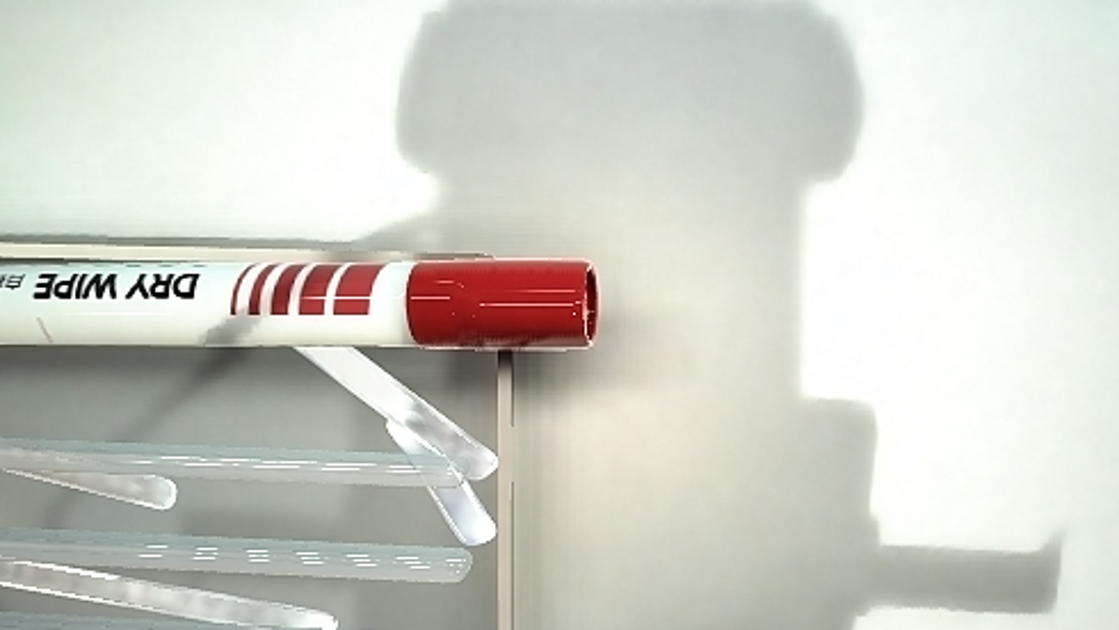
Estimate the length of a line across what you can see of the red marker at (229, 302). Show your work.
Physical span: about 1.5 cm
Endpoints: (229, 262), (229, 346)
Apparent span = 346 - 262 = 84 px
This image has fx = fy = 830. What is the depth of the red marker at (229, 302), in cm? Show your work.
Depth = focal length * physical span / apparent span = 830 * 1.5 / 84 = 14.8 cm
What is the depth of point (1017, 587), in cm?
17.1
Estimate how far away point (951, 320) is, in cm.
16.0
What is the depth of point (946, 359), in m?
0.162
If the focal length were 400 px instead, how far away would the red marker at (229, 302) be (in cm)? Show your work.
Depth = focal length * physical span / apparent span = 400 * 1.5 / 84 = 7.1 cm
